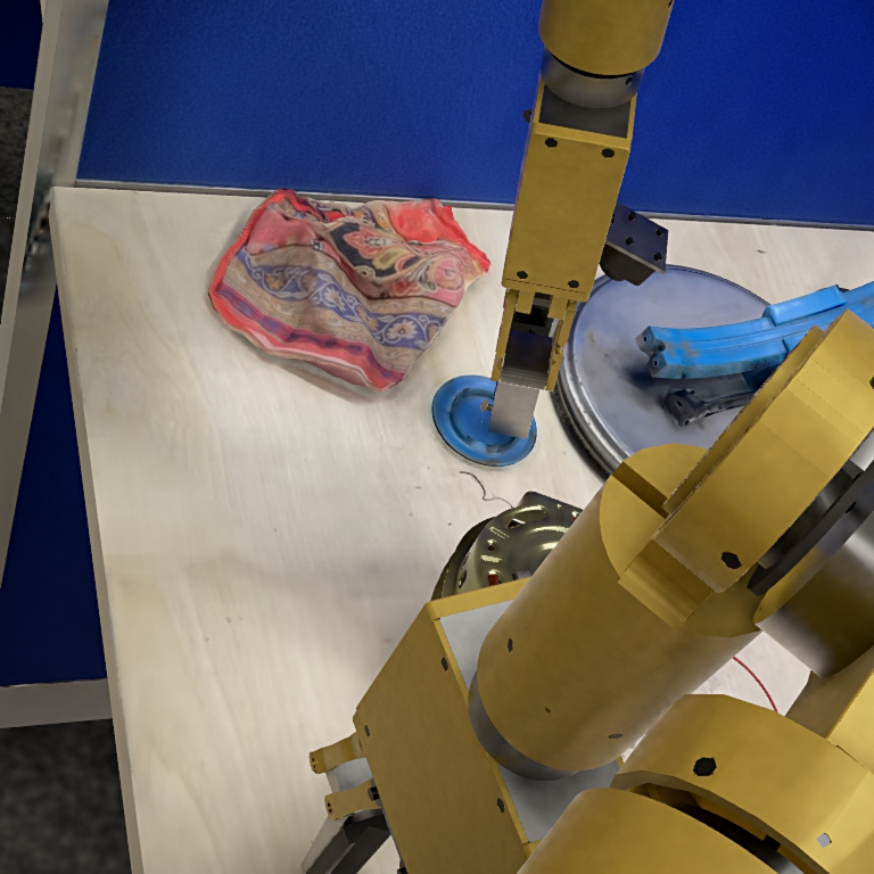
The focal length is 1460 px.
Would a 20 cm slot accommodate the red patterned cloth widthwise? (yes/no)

yes

